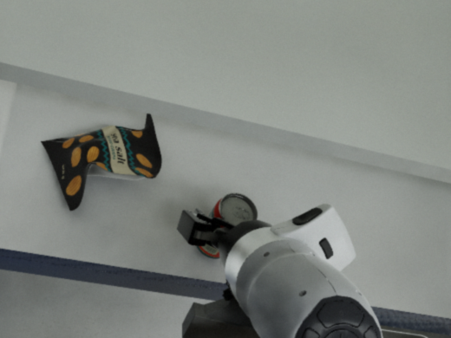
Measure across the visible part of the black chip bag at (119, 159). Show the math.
Real size ≈ 15.0 cm
Edges: (57, 175), (159, 149)
Size in pixels = √((159 - 57)² + (175 - 149)²) = 105 px
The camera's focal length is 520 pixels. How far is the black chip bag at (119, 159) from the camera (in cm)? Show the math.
Distance = focal length · real size / size in pixels = 520 · 15.0 / 105 = 74.3 cm
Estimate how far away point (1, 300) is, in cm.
127.8
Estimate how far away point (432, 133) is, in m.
0.503
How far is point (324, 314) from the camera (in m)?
0.372
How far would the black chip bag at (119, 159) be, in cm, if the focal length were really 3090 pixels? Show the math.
Distance = focal length · real size / size in pixels = 3090 · 15.0 / 105 = 441.4 cm
